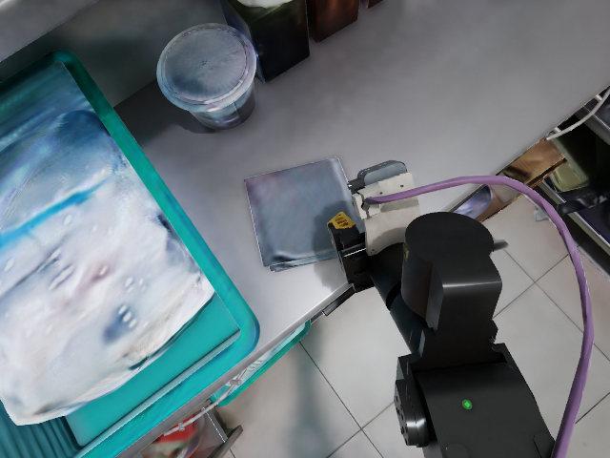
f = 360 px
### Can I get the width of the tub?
about 0.136 meters

